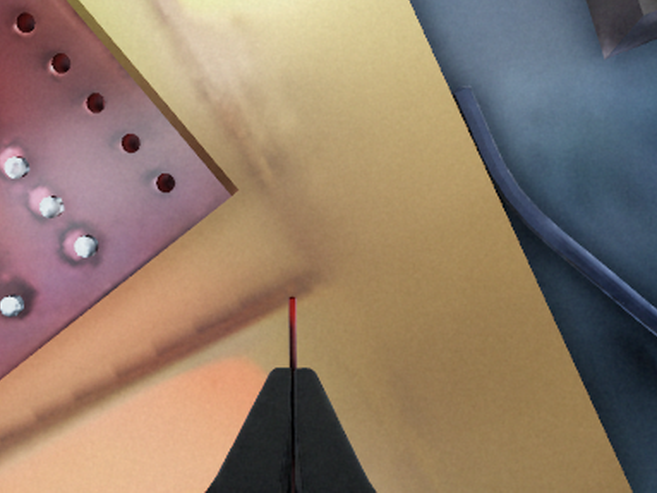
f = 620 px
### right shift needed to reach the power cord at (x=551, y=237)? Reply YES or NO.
YES

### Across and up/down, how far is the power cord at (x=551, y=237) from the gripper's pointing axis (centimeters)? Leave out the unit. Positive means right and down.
9, 3

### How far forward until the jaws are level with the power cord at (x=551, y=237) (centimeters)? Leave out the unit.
10

